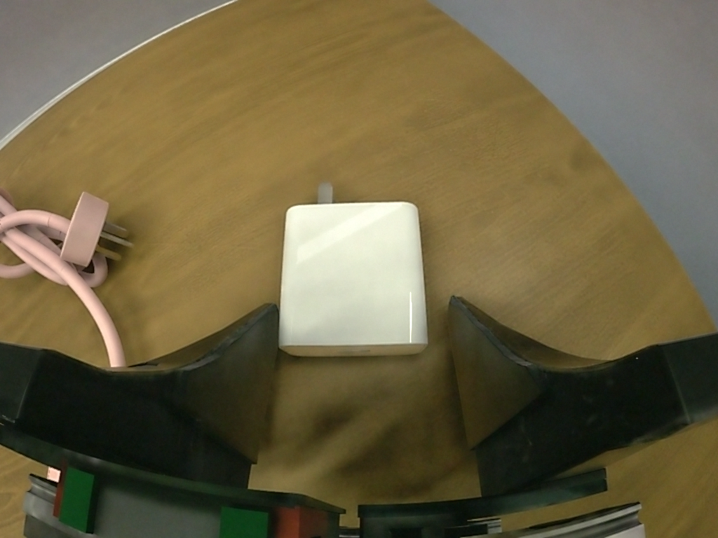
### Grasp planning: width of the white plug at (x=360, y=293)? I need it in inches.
Looks like 2.1 inches.

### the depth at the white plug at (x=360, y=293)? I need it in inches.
The depth is 5.2 inches.

